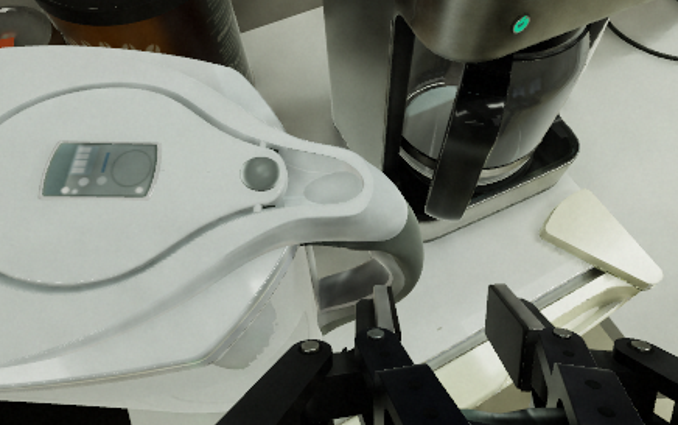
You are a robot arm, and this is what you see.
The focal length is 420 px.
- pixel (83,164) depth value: 0.148 m
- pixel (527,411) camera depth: 0.086 m
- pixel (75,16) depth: 0.347 m
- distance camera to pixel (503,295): 0.147 m
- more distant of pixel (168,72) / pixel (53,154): pixel (168,72)
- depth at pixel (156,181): 0.146 m
